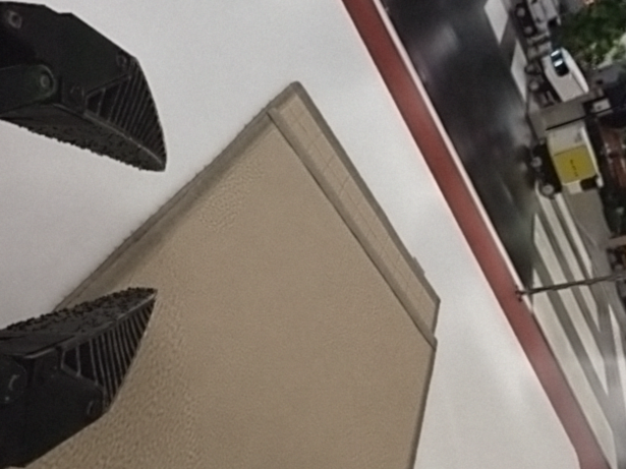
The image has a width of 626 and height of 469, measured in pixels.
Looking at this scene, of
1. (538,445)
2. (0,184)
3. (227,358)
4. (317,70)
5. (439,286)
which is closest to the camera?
(0,184)

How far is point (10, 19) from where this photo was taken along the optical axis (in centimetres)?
9.9

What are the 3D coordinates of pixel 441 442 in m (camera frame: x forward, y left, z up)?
(0.519, -0.140, -0.219)

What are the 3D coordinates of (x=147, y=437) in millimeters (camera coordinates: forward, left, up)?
(274, 87, -107)

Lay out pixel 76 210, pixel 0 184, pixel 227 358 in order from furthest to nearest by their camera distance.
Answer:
1. pixel 227 358
2. pixel 76 210
3. pixel 0 184

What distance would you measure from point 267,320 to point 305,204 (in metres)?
0.113

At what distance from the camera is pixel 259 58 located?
422mm

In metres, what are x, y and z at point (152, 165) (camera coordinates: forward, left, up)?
(0.187, 0.063, 0.028)

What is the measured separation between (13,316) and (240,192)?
0.165 meters

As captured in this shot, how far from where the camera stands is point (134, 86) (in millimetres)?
155

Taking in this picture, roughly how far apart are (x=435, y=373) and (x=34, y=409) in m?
0.484

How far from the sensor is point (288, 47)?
0.462m

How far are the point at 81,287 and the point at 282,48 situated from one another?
30.2cm

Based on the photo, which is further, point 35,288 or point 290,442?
point 290,442

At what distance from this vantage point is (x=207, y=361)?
0.311 metres

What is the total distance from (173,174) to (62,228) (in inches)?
3.20

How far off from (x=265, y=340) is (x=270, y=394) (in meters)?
0.036

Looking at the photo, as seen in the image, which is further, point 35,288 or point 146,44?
point 146,44

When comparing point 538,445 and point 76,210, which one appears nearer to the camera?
point 76,210

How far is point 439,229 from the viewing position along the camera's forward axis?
648 millimetres

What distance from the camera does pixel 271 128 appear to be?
40.6 centimetres

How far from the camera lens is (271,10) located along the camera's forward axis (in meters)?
0.453

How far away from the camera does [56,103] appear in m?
0.117
